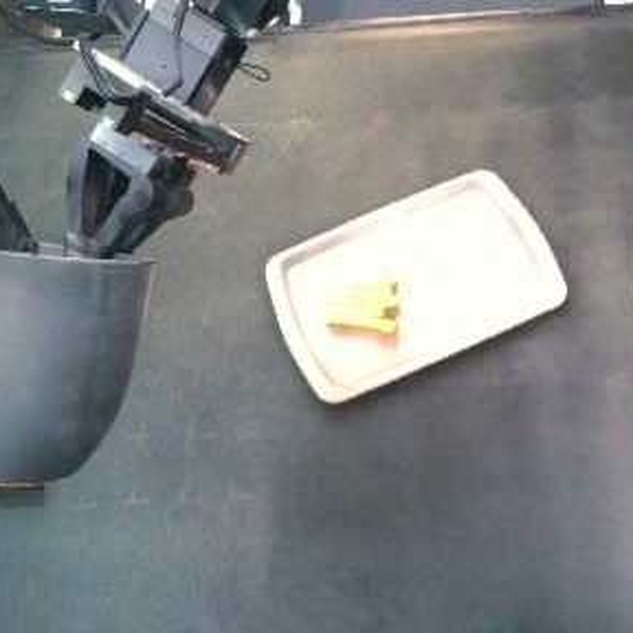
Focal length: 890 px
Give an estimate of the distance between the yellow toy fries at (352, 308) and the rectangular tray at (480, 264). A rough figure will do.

around 11 centimetres

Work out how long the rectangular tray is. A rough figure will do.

around 22 centimetres

